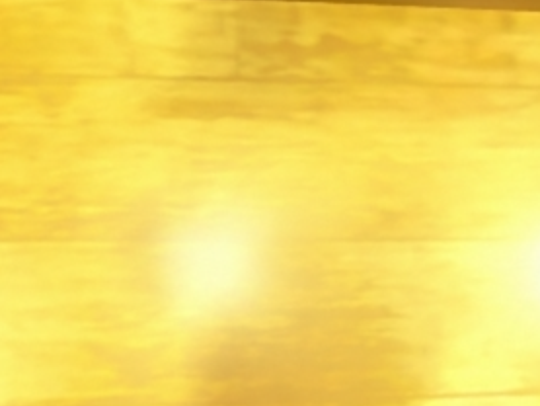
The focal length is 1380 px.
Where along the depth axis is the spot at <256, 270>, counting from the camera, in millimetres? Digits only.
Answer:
1173
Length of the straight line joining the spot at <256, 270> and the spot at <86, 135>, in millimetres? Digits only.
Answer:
183
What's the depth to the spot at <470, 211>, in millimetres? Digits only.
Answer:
1229
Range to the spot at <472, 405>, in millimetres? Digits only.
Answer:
1225
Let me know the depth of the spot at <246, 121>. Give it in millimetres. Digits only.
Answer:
1173
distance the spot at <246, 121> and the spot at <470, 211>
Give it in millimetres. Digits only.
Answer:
219
